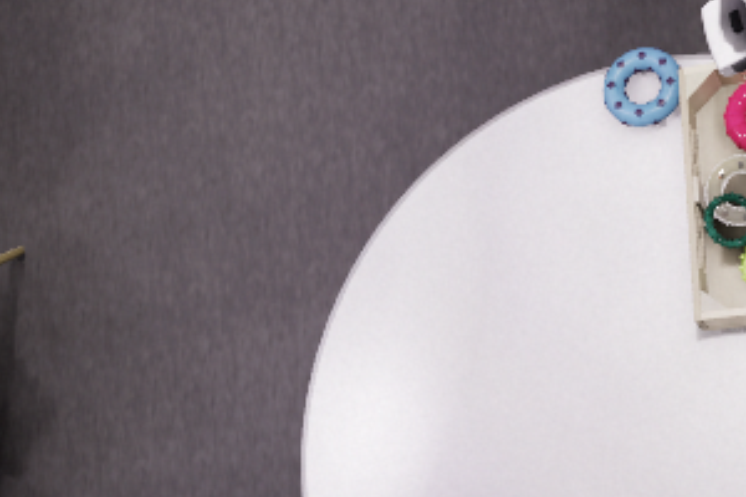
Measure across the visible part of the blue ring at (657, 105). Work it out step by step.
True span ≈ 9.5 cm
Edge pixels: (641, 47), (641, 126)
Span in the image = 126 - 47 = 79 px
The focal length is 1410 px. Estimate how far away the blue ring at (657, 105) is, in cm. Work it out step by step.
Distance = focal length × true span / span in the image = 1410 × 9.5 / 79 = 169.6 cm
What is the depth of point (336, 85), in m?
3.050
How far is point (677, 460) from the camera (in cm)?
157.8
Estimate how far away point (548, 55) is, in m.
2.912
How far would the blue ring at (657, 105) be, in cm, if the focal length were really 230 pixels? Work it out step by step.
Distance = focal length × true span / span in the image = 230 × 9.5 / 79 = 27.7 cm
